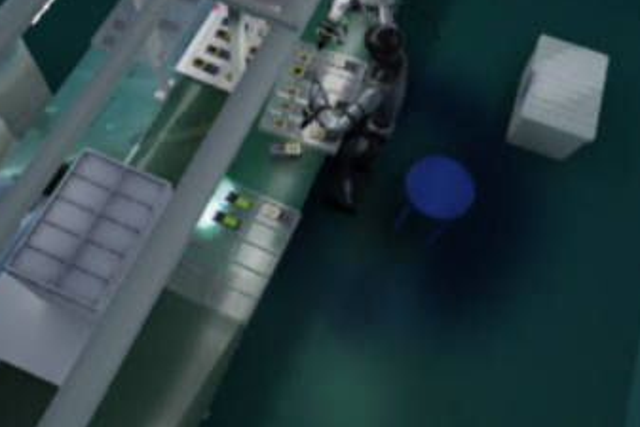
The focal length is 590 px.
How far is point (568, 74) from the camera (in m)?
3.31
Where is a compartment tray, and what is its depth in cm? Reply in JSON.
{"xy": [116, 215], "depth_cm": 195.7}
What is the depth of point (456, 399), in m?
2.83
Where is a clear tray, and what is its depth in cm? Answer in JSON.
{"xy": [213, 249], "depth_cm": 226.2}
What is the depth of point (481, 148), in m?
3.42
